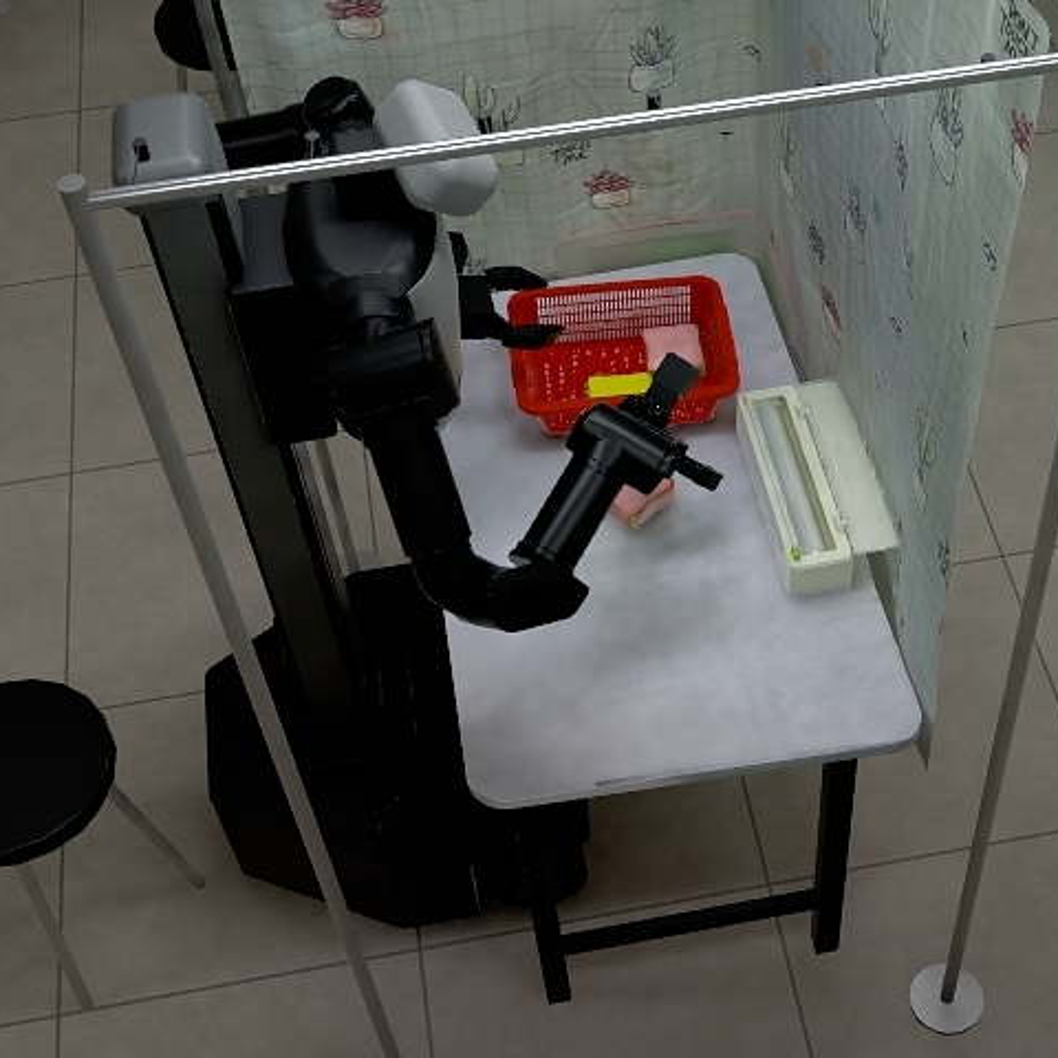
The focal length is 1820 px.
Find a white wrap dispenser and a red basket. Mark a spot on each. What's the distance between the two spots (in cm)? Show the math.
White wrap dispenser: pixel (851, 472), depth ≈ 261.8 cm
Red basket: pixel (710, 320), depth ≈ 280.9 cm
Difference across the image ≈ 31.2 cm
Depth difference = 280.9 − 261.8 = 19.1 cm
Distance = √(difference across the image² + depth difference²) = √(31.2² + 19.1²) = 36.6 cm
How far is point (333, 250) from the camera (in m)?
2.159
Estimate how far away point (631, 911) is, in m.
3.089
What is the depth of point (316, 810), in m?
2.910
